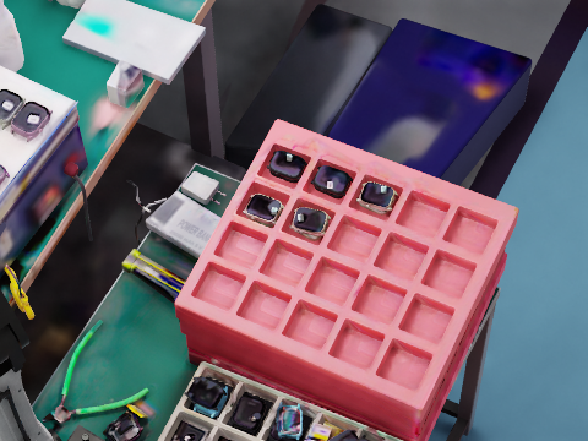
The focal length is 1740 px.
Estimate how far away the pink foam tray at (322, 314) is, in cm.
237.0
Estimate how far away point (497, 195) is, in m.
3.137
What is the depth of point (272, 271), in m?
2.372
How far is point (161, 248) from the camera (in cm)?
255.7
